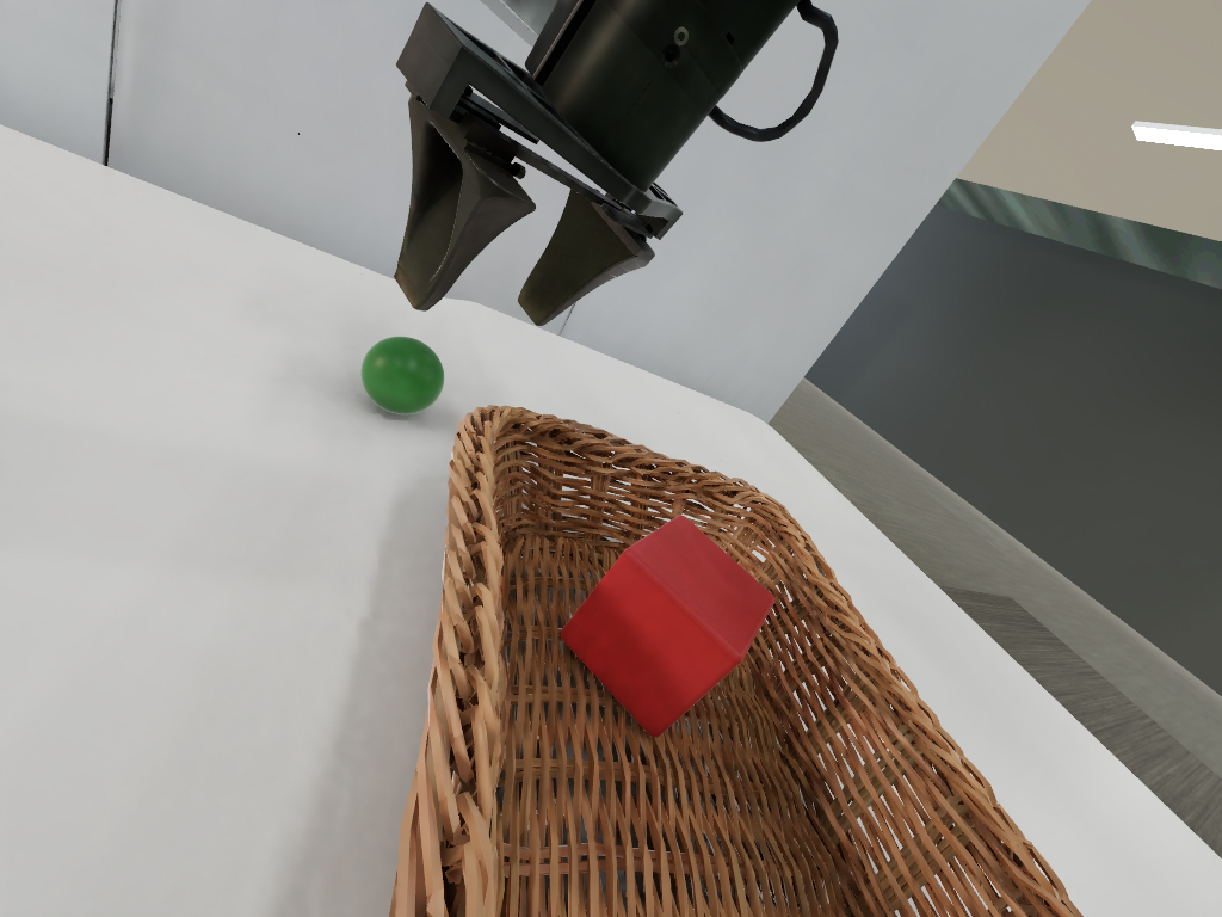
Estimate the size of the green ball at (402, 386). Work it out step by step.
Actual size ~ 4.2 cm
Opposite edges: (402, 336), (402, 414)
Apparent size = 414 - 336 = 78 px
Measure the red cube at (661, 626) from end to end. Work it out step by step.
Actual size ~ 6.7 cm
Opposite edges: (603, 685), (731, 557)
Apparent size = sqrt((731 - 603)**2 + (685 - 557)**2) = 181 px
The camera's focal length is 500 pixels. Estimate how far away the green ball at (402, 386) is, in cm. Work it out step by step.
Depth = focal length * actual size / apparent size = 500 * 4.2 / 78 = 26.9 cm
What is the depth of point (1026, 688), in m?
0.444
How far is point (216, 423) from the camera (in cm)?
21.8
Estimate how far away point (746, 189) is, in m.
0.571
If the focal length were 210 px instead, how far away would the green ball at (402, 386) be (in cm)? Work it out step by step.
Depth = focal length * actual size / apparent size = 210 * 4.2 / 78 = 11.3 cm
